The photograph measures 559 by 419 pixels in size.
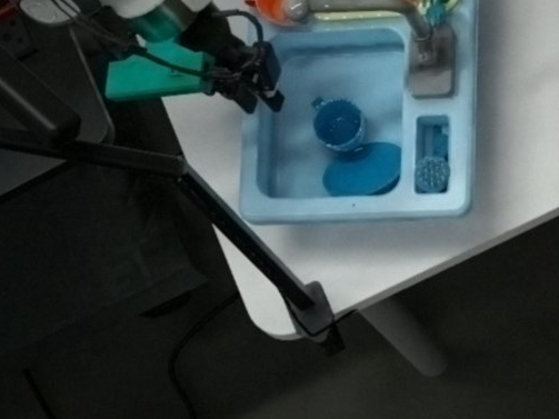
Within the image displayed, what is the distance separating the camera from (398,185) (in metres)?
2.36

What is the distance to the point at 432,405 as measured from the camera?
306.0 centimetres

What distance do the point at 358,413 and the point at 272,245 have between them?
66.2 centimetres

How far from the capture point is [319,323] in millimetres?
2442

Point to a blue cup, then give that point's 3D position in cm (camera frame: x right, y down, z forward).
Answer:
(337,121), at (6.7, -10.2, 246.4)

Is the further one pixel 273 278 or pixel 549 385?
pixel 549 385

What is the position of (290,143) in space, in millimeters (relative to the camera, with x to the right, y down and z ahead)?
(13, -76, 2474)

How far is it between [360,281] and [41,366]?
0.93 meters

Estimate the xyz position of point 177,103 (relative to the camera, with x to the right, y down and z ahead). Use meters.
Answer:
(-0.123, -0.127, 2.573)

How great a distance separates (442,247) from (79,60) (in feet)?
1.57

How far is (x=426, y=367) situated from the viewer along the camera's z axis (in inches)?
118.64

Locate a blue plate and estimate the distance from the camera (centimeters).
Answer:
(376, 159), 243.0 centimeters

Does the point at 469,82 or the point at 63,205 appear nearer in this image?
the point at 469,82

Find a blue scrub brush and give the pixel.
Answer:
[433, 171]

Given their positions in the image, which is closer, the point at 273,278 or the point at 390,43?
the point at 273,278

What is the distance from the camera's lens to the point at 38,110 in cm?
194.8

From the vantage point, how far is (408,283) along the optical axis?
244.8 cm

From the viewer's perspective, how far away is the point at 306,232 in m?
2.48

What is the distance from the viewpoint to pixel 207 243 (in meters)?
3.23

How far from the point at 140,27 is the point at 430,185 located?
0.37 meters
